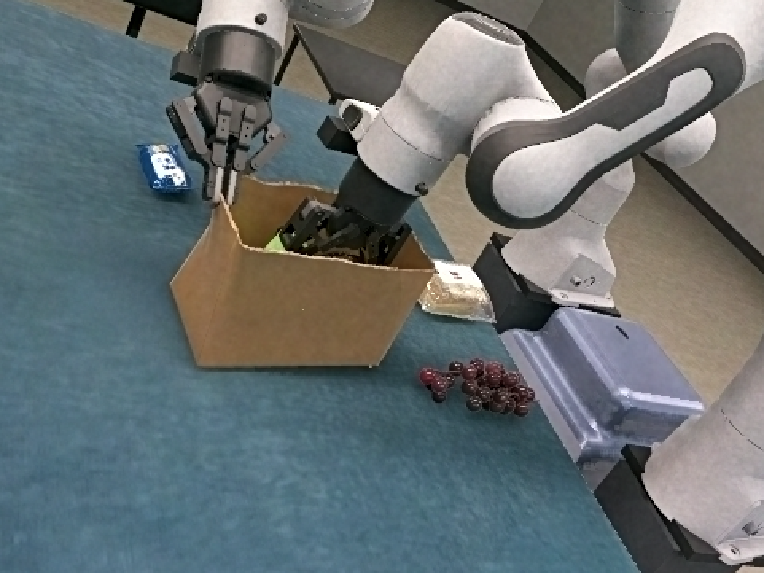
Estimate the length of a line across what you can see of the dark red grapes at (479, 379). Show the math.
Actual size ~ 6.4 cm
Edge pixels: (476, 412), (481, 359)
Apparent size = sqrt((481 - 476)**2 + (412 - 359)**2) = 53 px
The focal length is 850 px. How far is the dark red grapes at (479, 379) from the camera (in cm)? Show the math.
Depth = focal length * actual size / apparent size = 850 * 6.4 / 53 = 102.6 cm
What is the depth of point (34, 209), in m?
0.935
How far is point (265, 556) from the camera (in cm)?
70.4
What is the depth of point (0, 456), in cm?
66.0
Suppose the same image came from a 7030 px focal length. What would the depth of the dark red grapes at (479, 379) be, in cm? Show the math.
Depth = focal length * actual size / apparent size = 7030 * 6.4 / 53 = 848.9 cm
